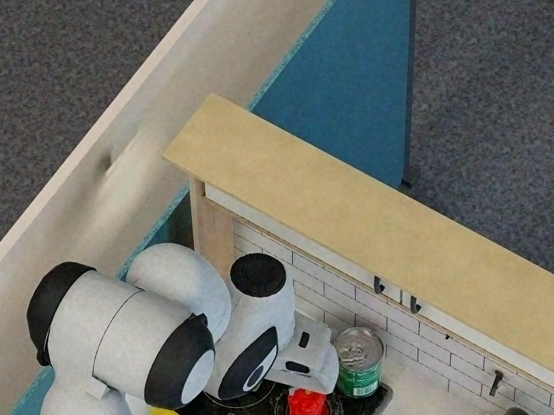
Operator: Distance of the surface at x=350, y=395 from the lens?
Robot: Around 13.0 feet.
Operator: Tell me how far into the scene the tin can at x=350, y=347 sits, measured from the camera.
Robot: The tin can at x=350, y=347 sits about 12.9 feet away.
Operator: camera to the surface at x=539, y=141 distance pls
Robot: That's 16.2 feet.
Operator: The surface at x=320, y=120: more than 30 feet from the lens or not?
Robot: no
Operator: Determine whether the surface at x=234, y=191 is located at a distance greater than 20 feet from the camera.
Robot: no
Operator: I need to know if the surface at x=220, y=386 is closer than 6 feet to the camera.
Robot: no
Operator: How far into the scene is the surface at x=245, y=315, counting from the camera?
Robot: Looks like 11.9 feet.
